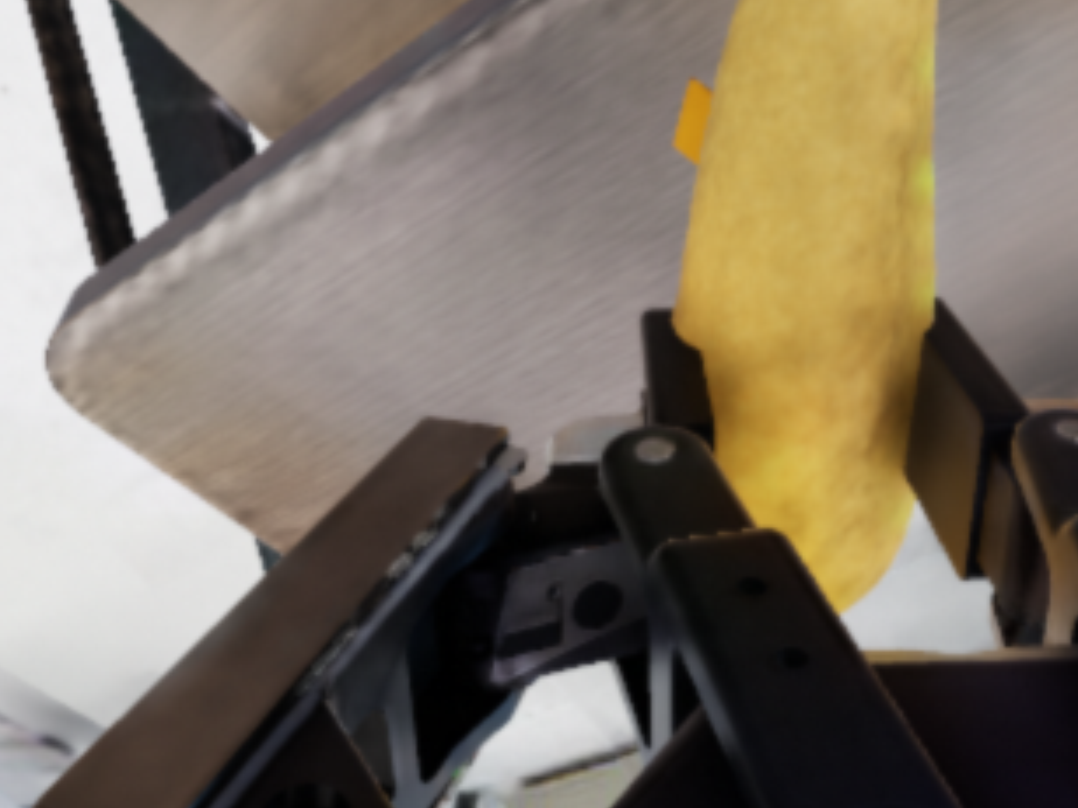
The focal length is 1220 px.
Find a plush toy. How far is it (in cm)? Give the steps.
Pixel: (817, 362)
Endpoints: (689, 213), (933, 215)
Size in pixels = √((933 − 689)² + (215 − 213)²) = 244 px
Real size ≈ 2.9 cm
Depth = focal length × real size ÷ size in pixels = 1220 × 2.9 ÷ 244 = 14.5 cm
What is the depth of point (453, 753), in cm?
11.9
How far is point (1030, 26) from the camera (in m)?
0.196
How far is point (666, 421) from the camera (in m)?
0.136
